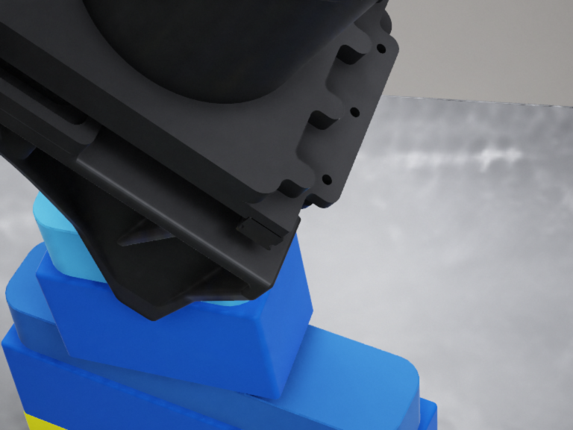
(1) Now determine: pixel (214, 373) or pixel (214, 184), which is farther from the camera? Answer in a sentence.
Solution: Pixel (214, 373) is further.
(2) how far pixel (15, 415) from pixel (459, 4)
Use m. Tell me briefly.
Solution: Around 1.540m, point to point.
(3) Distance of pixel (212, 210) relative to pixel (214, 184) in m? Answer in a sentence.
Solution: That's roughly 0.020m.
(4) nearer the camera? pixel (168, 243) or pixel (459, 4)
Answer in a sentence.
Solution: Pixel (168, 243) is nearer.
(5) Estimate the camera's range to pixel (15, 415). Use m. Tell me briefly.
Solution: Roughly 0.588m from the viewpoint.
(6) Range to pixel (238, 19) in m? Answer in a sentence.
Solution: Its depth is about 0.331m.
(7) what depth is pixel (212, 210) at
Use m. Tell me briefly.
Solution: About 0.379m.
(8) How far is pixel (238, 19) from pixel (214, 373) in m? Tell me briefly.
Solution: roughly 0.158m
